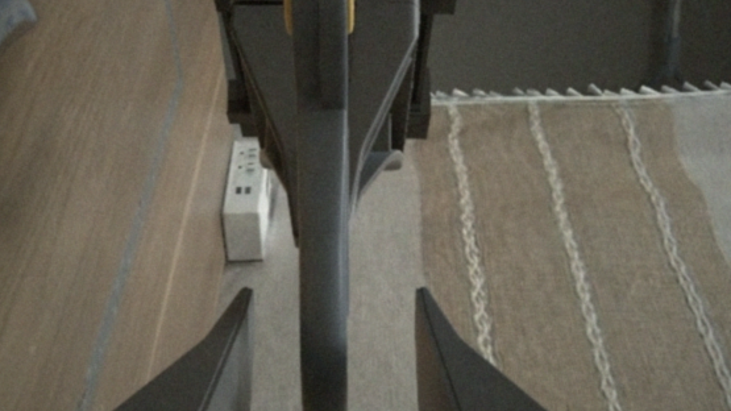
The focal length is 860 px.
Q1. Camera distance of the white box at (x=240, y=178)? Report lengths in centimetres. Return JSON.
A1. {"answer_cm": 98}

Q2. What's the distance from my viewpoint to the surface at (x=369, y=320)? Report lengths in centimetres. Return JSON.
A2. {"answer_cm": 88}

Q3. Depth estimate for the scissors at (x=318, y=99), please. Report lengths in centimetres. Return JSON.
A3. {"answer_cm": 19}

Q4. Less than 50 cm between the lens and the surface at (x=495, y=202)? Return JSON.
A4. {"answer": false}

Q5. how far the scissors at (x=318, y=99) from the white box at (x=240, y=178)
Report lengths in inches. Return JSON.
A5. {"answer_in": 31}

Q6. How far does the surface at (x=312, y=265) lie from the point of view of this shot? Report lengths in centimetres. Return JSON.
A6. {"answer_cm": 19}

